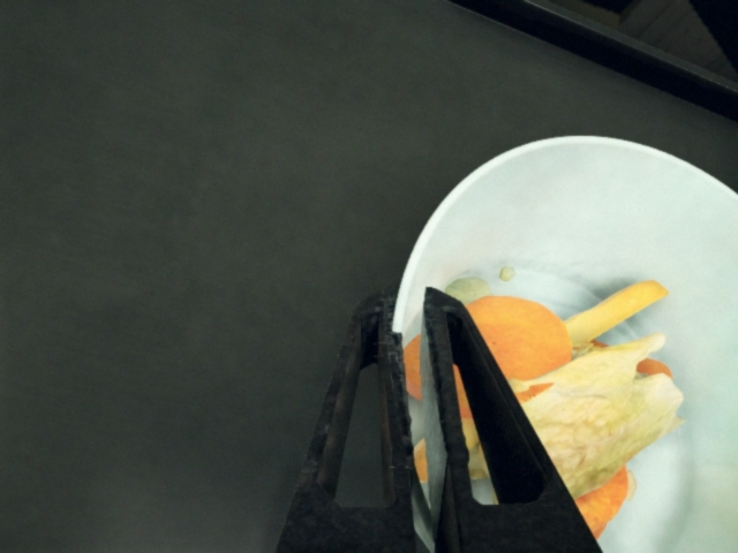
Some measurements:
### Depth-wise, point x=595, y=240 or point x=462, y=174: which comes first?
point x=595, y=240

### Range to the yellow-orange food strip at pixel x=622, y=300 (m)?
0.167

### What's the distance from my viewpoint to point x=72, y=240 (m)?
0.158

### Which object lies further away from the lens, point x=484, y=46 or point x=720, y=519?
point x=484, y=46

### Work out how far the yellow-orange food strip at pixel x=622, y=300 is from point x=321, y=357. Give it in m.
0.083

